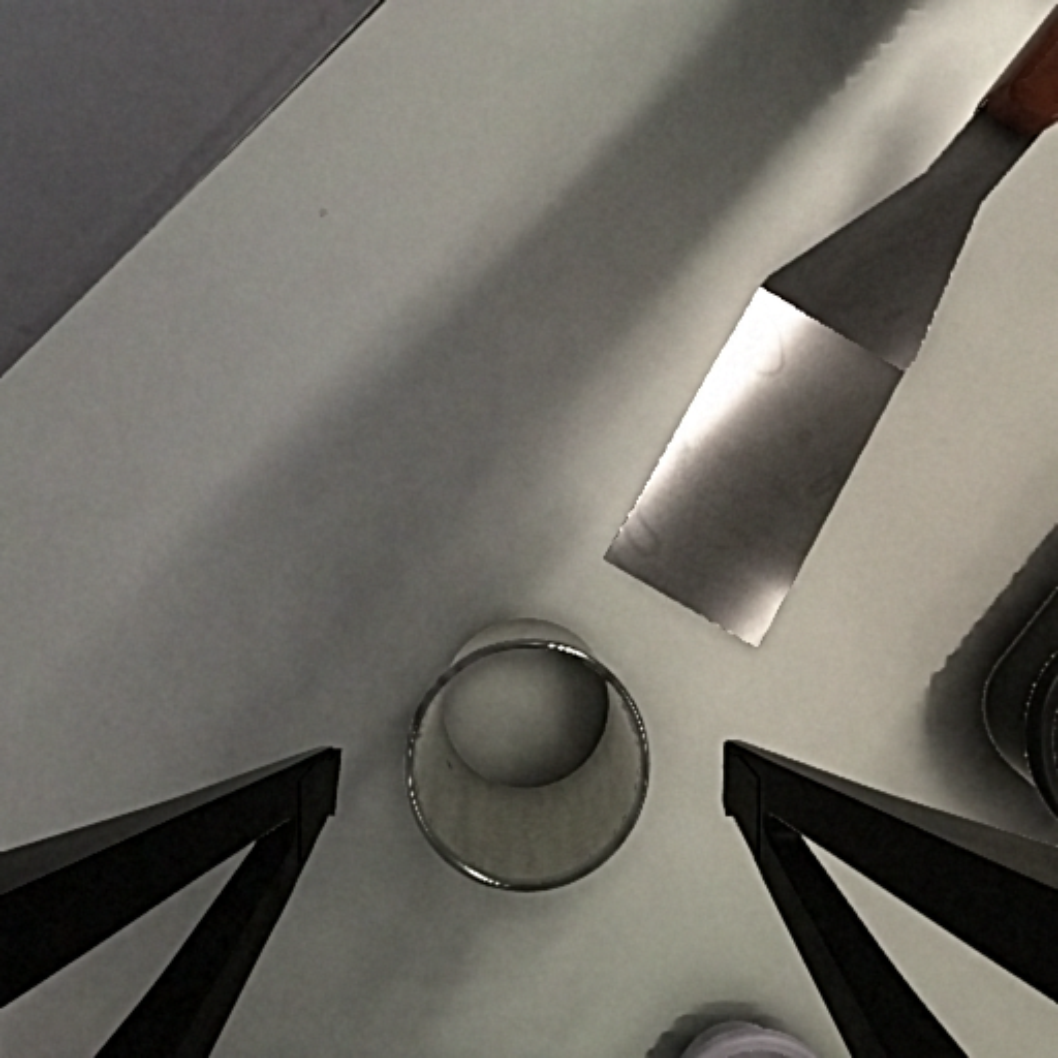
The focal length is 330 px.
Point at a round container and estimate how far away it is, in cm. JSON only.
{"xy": [478, 827], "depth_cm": 10.6}
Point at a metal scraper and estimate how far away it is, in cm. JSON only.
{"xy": [821, 412], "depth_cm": 13.4}
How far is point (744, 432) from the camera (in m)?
0.133
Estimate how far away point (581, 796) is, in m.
0.115
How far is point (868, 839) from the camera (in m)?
0.047
